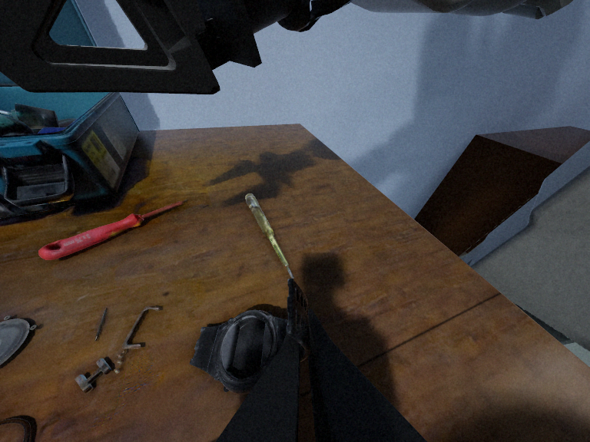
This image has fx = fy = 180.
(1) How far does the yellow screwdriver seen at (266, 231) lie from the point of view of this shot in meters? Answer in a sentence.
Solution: The camera is 0.212 m from the yellow screwdriver seen at (266, 231).
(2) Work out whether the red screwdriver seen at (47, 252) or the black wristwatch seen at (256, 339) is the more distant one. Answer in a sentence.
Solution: The red screwdriver is deeper.
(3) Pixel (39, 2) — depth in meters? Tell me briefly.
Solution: Maybe 0.064 m.
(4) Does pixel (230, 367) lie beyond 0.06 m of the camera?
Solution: yes
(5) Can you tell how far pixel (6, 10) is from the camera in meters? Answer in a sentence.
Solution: It's roughly 0.062 m from the lens.
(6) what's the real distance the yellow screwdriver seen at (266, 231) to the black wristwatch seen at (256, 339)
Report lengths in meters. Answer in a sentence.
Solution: I'd say 0.112 m.
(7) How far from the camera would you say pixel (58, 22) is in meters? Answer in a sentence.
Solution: It's about 0.310 m away.
